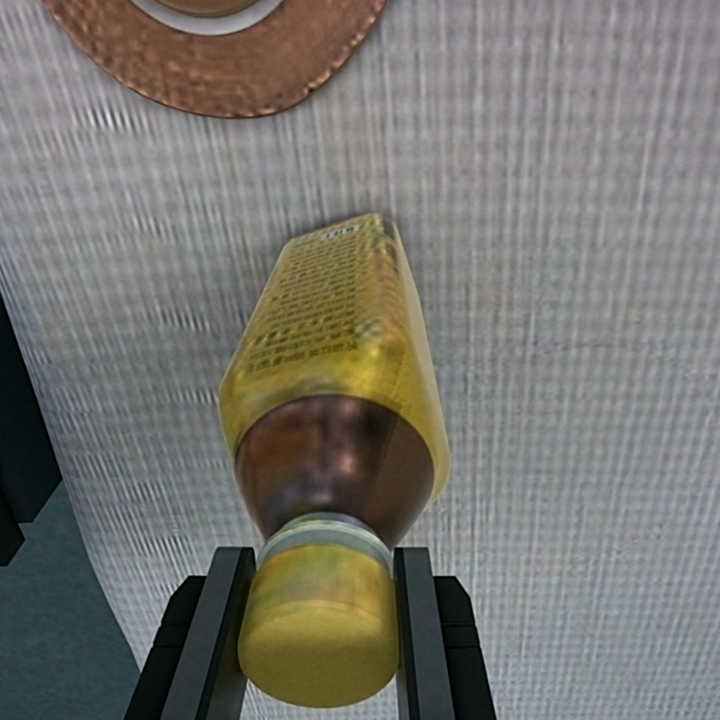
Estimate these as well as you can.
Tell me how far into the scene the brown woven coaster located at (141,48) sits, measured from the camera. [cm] approx. 24.4 cm
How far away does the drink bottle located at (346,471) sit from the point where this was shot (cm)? approx. 12.2 cm
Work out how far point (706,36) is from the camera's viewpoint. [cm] approx. 24.9 cm
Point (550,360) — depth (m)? approx. 0.324 m
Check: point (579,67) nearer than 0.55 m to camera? yes
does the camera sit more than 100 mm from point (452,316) yes
